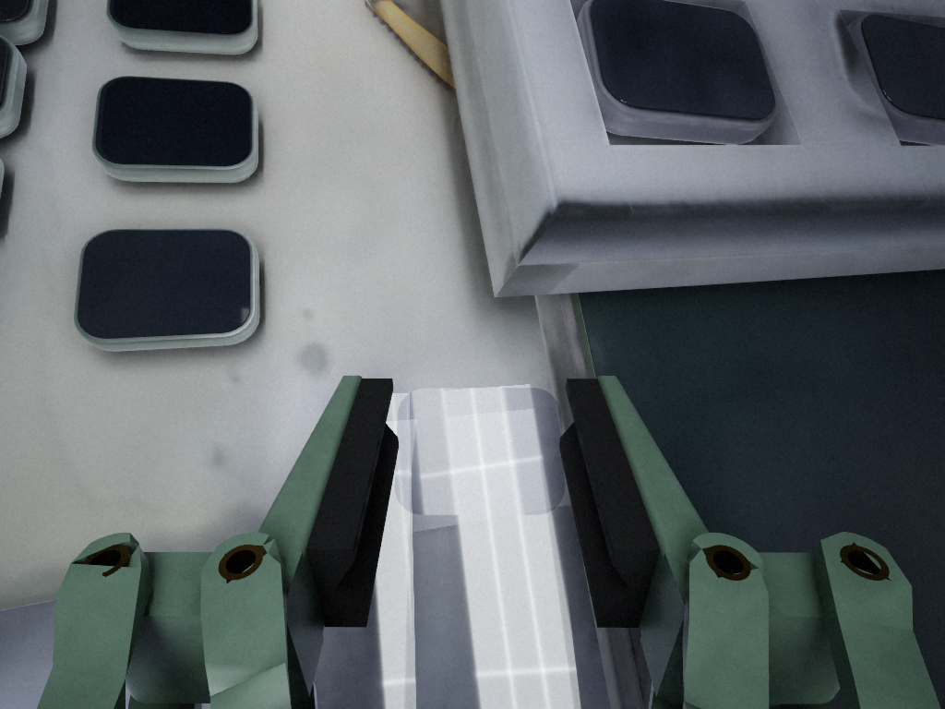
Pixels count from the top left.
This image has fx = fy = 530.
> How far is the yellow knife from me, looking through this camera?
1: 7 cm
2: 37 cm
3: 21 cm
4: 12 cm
3
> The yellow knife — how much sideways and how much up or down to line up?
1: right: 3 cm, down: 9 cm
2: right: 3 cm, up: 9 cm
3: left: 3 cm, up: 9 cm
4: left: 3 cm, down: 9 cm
3
